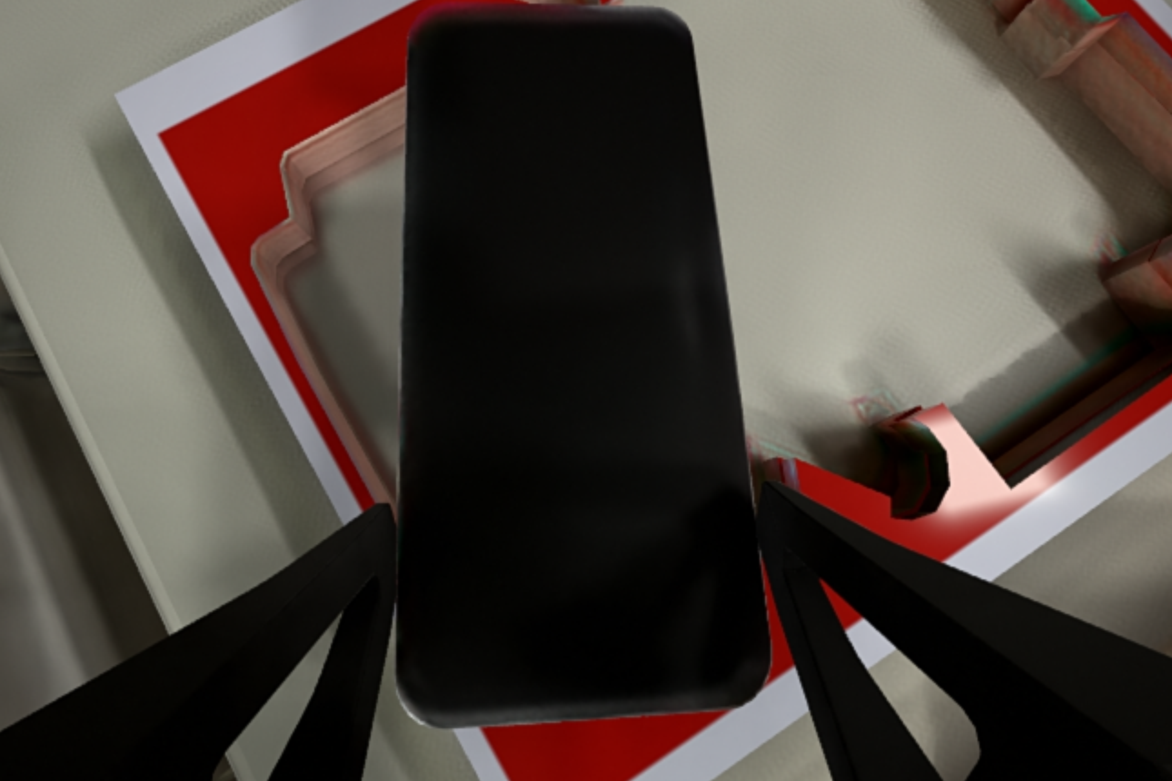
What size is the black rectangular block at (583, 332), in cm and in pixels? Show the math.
Real span ≈ 17.1 cm
Endpoints: (583, 5), (583, 720)
Span in the image = 720 - 5 = 715 px
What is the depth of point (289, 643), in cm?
7.4
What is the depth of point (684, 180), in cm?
13.7
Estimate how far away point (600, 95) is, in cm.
14.0
